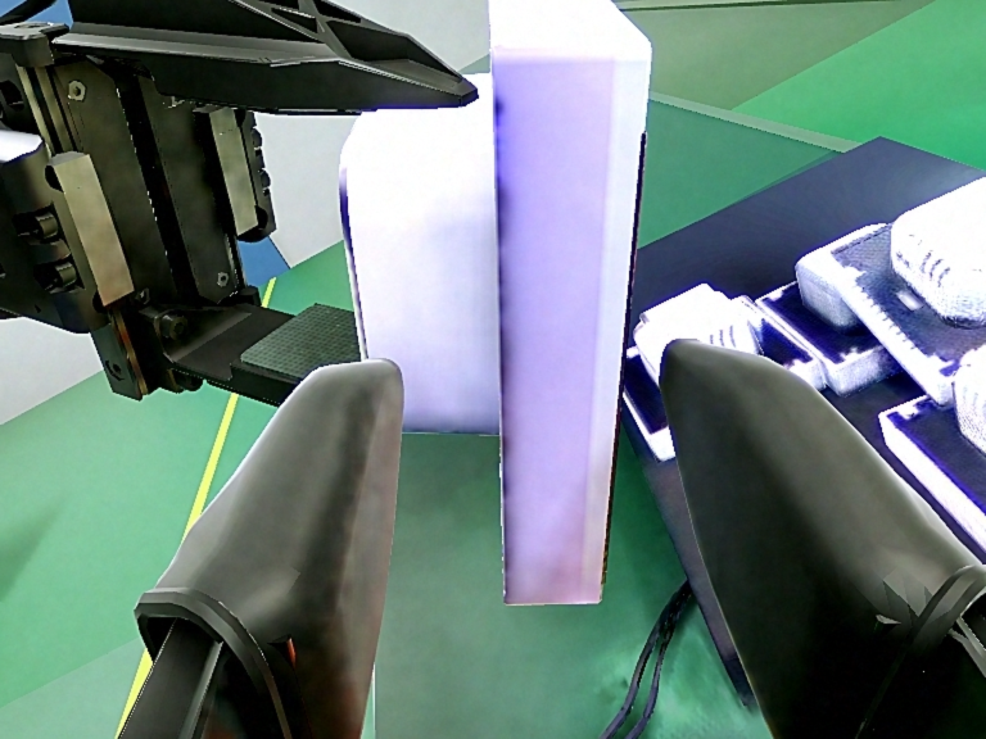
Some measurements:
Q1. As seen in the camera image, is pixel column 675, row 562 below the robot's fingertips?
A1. Yes.

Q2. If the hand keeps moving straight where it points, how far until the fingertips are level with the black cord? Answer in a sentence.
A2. The axial distance from the jaws to the black cord is 120 mm.

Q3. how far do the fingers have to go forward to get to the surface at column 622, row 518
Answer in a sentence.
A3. The forward offset of the surface at column 622, row 518 from the gripper's fingertips along the tool axis is 181 mm.

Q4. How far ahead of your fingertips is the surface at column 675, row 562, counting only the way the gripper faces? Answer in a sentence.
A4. The approach-axis offset between the TCP and the surface at column 675, row 562 is 141 mm.

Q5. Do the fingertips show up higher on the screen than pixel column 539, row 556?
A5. Yes.

